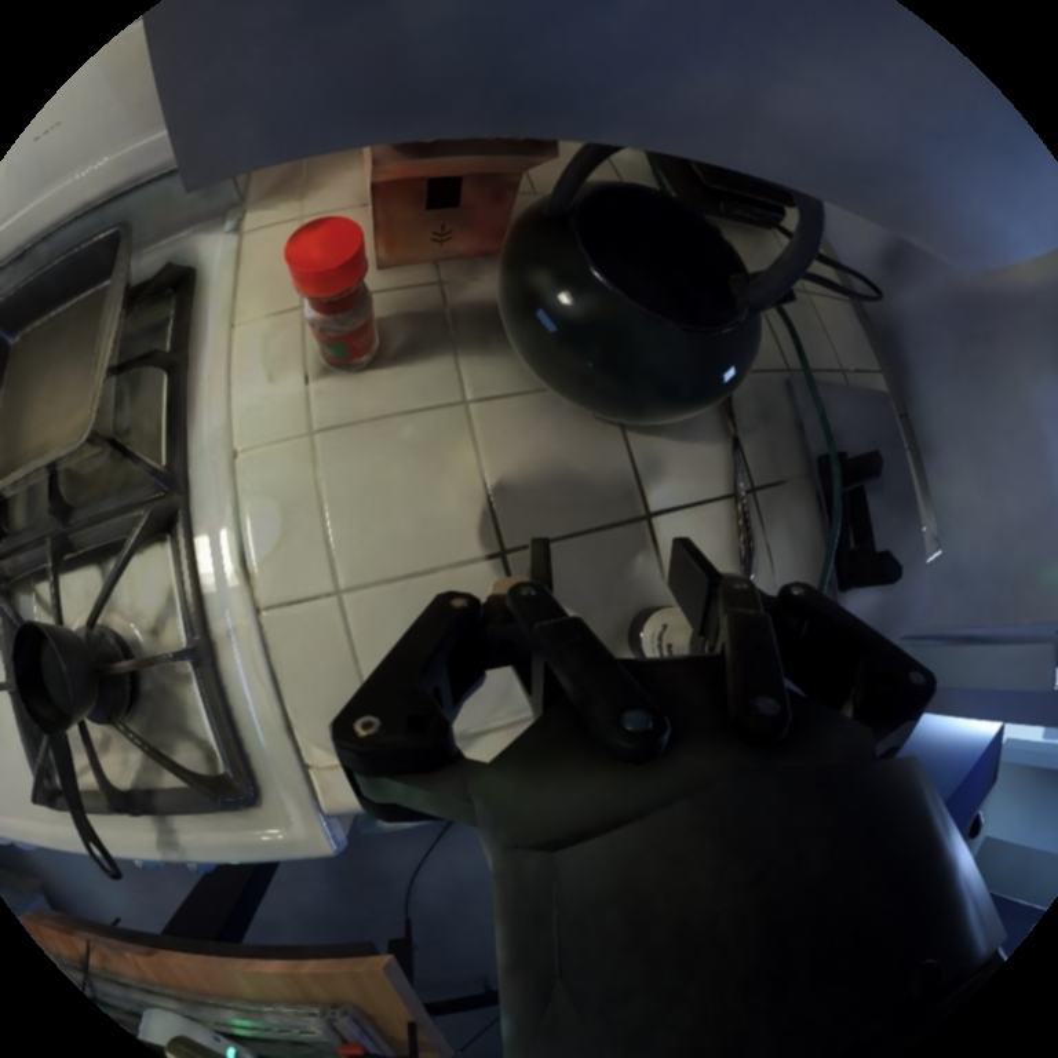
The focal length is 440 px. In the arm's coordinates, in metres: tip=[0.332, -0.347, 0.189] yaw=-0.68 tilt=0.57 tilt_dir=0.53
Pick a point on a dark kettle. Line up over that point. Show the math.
Dark kettle: pixel (639, 328)
Going straight down, the gripper lands at: (531, 572)
Offset right in the picture: about 0.043 m
Offset up in the picture: about 0.133 m
Picture right, in the arm's axes = (cos(yaw), sin(yaw)) = (cos(-0.68), sin(-0.68)) = (0.778, -0.629)
Picture up, in the arm's axes = (-sin(yaw), cos(yaw)) = (0.629, 0.778)
Move = offset right * picture right + offset up * picture up = 0.043 * (0.778, -0.629) + 0.133 * (0.629, 0.778) = (0.117, 0.076) m
Target = tip + move = (0.332, -0.347) + (0.117, 0.076) = (0.449, -0.271) m
Distance to move = sqrt(0.117^2 + 0.076^2) = 0.140 m
Lined up to begin with (within 0.02 m)? 0.140 >= 0.02, so no
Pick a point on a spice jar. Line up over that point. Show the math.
Spice jar: pixel (347, 342)
Going straight down, the gripper lands at: (531, 572)
Offset right in the picture: about -0.128 m
Offset up in the picture: about 0.139 m
Picture right, in the arm's axes = (cos(yaw), sin(yaw)) = (cos(-0.68), sin(-0.68)) = (0.778, -0.629)
Picture up, in the arm's axes = (-sin(yaw), cos(yaw)) = (0.629, 0.778)
Move = offset right * picture right + offset up * picture up = -0.128 * (0.778, -0.629) + 0.139 * (0.629, 0.778) = (-0.012, 0.189) m
Target = tip + move = (0.332, -0.347) + (-0.012, 0.189) = (0.320, -0.158) m
Distance to move = sqrt((-0.012)^2 + 0.189^2) = 0.189 m
Lined up to begin with (within 0.02 m)? 0.189 >= 0.02, so no
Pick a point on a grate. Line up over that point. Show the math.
Grate: pixel (179, 284)
Going straight down, the gripper lands at: (531, 572)
Offset right in the picture: about -0.318 m
Offset up in the picture: about 0.243 m
Picture right, in the arm's axes = (cos(yaw), sin(yaw)) = (cos(-0.68), sin(-0.68)) = (0.778, -0.629)
Picture up, in the arm's axes = (-sin(yaw), cos(yaw)) = (0.629, 0.778)
Move = offset right * picture right + offset up * picture up = -0.318 * (0.778, -0.629) + 0.243 * (0.629, 0.778) = (-0.095, 0.389) m
Target = tip + move = (0.332, -0.347) + (-0.095, 0.389) = (0.237, 0.042) m
Distance to move = sqrt((-0.095)^2 + 0.389^2) = 0.400 m
Lined up to begin with (within 0.02 m)? 0.400 >= 0.02, so no
